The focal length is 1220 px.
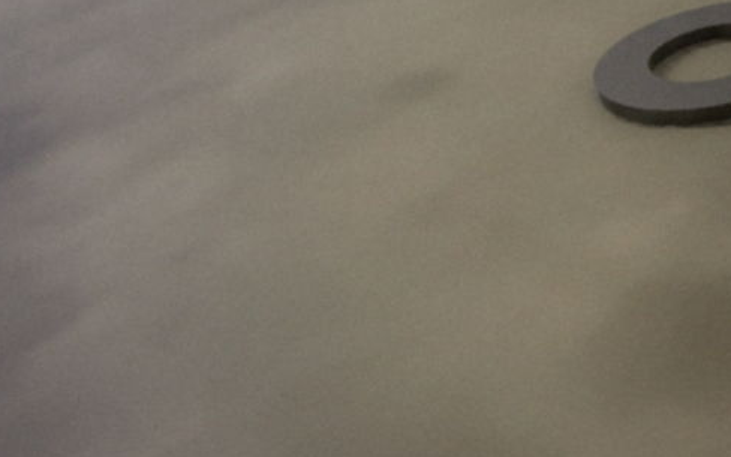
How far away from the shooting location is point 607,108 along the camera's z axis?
22.2 cm

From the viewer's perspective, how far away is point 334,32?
30.8 cm

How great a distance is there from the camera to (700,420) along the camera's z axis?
0.145 metres

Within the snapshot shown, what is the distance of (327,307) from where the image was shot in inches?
7.68

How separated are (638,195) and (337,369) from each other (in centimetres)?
5.6

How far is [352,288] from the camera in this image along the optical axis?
0.649 ft

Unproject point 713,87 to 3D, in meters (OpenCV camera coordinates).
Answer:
(0.061, -0.025, 0.210)

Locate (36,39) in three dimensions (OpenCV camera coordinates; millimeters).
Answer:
(-99, -57, 385)

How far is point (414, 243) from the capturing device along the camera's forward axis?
0.204 metres

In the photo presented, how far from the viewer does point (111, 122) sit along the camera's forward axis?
300 mm

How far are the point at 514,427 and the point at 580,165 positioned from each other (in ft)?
0.221

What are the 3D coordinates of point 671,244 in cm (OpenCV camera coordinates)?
(4.6, 0.2, 17.9)

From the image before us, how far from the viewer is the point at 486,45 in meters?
0.269

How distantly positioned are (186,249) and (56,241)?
0.035 metres

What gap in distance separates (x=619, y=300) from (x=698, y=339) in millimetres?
16

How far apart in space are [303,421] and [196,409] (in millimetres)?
19

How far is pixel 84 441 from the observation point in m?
0.185

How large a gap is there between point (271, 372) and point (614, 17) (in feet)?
0.401
